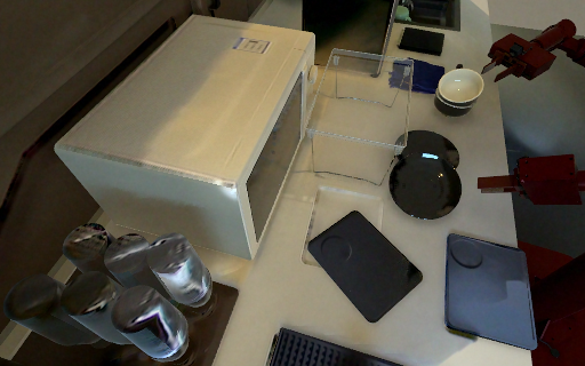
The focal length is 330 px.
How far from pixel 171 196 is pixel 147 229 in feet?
0.607

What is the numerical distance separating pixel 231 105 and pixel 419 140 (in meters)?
0.512

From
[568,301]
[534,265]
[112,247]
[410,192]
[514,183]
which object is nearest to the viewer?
[112,247]

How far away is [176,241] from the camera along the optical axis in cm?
45.2

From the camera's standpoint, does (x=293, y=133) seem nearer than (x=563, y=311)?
Yes

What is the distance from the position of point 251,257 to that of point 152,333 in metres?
0.248

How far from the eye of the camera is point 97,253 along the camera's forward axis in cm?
44.7

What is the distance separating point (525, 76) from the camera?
89.6 cm

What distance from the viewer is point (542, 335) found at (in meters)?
1.155

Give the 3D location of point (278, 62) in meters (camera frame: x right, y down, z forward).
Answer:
(-0.028, -0.233, 0.636)

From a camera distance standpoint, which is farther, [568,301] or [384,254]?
[568,301]

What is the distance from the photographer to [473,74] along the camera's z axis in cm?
85.7

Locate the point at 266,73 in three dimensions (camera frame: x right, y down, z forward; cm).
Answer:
(-4.8, -20.4, 61.3)

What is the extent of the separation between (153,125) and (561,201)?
744 millimetres

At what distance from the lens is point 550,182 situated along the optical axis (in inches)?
21.50

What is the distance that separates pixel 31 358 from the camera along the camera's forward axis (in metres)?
0.542

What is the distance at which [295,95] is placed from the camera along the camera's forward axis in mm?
653
